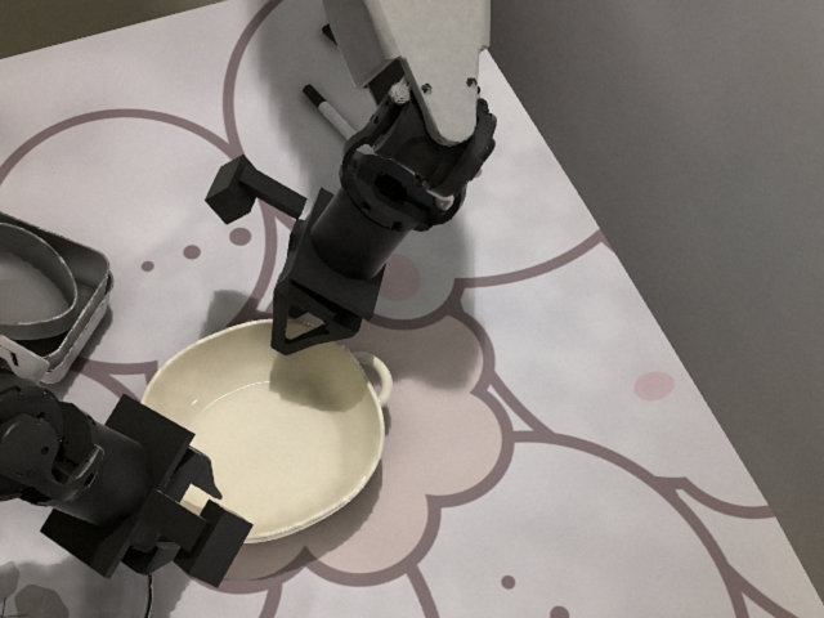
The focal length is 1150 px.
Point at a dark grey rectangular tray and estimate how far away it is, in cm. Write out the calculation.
Position in the image: (92, 325)
Edges: (49, 383), (113, 283)
Apparent size = √((113 − 49)² + (383 − 283)²) = 119 px
Physical size ≈ 8.9 cm
Distance from the camera = focal length × physical size / apparent size = 1150 × 8.9 / 119 = 86.0 cm
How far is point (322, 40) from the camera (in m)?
1.09
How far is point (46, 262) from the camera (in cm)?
89.3
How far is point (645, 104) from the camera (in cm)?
142.8
